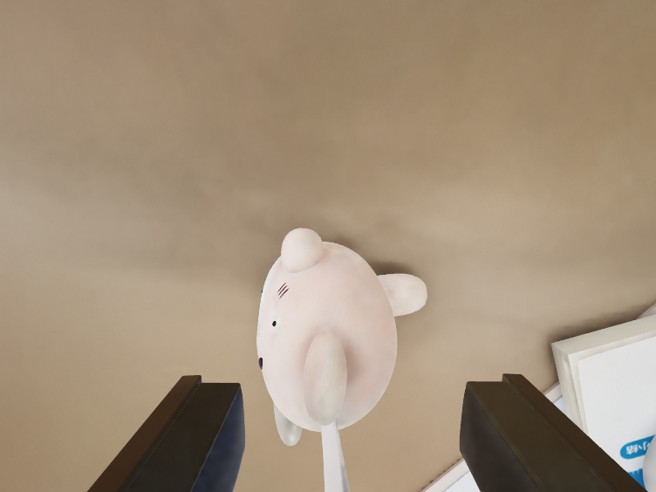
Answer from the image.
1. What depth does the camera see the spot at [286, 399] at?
The depth is 10.4 cm.
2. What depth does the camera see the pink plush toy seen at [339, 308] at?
The depth is 10.5 cm.
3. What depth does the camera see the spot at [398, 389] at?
The depth is 19.9 cm.
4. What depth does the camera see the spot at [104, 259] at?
The depth is 18.1 cm.
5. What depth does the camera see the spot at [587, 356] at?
The depth is 17.3 cm.
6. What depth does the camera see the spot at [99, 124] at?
The depth is 16.5 cm.
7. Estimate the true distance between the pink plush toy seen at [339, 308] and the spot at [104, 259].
They're about 17.2 cm apart.
